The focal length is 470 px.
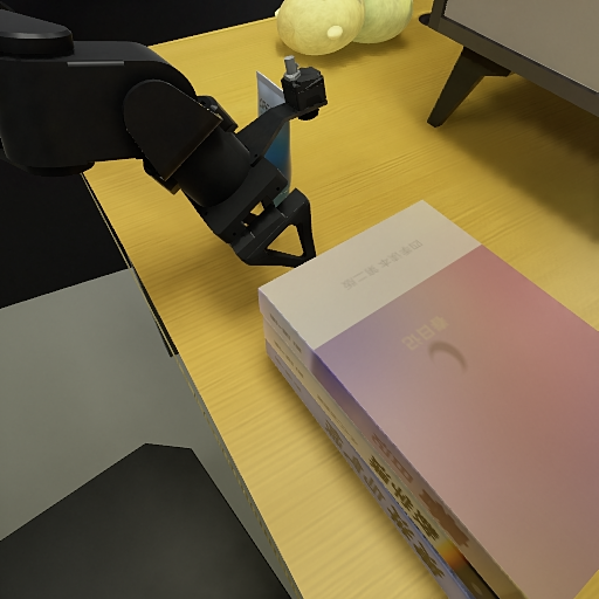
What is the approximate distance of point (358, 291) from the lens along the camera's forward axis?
0.322 metres

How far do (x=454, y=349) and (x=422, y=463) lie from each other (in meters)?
0.079

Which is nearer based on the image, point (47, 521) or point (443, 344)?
point (443, 344)

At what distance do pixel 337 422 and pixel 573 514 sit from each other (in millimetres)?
141

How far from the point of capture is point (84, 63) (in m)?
0.254

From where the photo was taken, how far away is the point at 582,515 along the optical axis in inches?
9.26

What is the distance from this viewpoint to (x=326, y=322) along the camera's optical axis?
0.306m

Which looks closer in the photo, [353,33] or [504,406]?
[504,406]

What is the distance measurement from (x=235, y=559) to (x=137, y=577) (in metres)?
0.154

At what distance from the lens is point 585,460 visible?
0.828ft

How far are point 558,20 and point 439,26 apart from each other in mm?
139

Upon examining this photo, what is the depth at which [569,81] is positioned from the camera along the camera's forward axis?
425mm

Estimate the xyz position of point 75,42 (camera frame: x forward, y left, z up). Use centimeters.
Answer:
(28.9, 13.9, 15.9)

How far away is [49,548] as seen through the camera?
0.755 m

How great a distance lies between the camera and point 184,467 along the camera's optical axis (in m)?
0.836

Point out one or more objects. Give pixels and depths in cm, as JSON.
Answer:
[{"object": "blue violet book", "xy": [422, 550], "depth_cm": 29.0}]

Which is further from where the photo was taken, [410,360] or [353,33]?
[353,33]

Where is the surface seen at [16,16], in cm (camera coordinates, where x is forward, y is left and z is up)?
(27.7, 16.8, 16.8)
